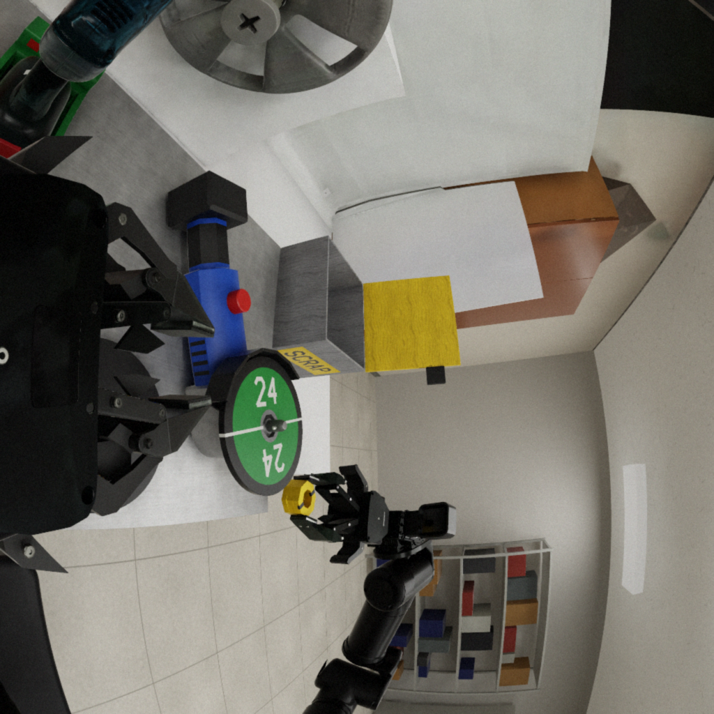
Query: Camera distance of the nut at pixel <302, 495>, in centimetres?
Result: From the viewpoint of this photo, the nut at pixel <302, 495> is 38.4cm away.
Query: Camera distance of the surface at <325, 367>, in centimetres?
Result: From the viewpoint of this photo, the surface at <325, 367> is 64.7cm away.
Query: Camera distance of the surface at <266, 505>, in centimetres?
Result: From the viewpoint of this photo, the surface at <266, 505> is 44.5cm away.
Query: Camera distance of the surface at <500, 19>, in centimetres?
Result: From the viewpoint of this photo, the surface at <500, 19> is 52.4cm away.
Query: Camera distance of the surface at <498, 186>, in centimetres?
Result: From the viewpoint of this photo, the surface at <498, 186> is 105.2cm away.
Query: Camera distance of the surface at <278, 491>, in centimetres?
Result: From the viewpoint of this photo, the surface at <278, 491> is 33.7cm away.
